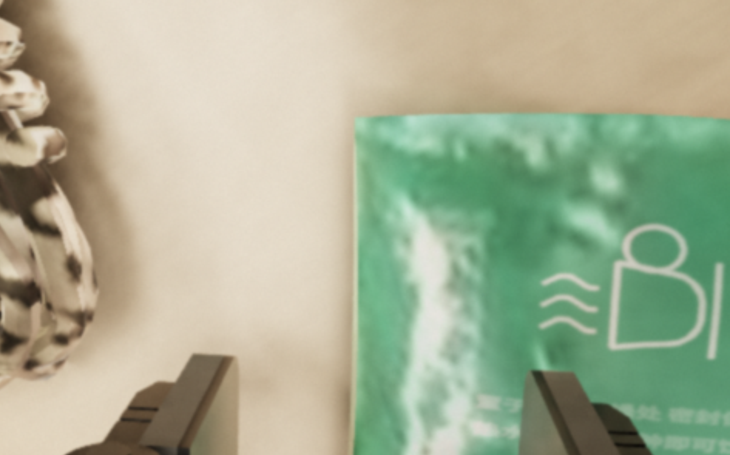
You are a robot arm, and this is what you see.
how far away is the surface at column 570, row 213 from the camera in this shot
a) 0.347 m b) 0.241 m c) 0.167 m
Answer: c
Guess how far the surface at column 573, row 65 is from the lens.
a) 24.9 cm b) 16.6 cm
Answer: b
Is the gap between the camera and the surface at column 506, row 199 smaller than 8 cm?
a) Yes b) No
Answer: b
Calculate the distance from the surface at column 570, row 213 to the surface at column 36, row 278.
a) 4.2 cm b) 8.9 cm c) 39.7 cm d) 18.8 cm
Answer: b
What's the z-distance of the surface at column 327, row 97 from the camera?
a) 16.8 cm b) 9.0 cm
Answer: a
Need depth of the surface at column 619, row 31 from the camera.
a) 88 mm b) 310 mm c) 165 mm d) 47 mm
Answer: c
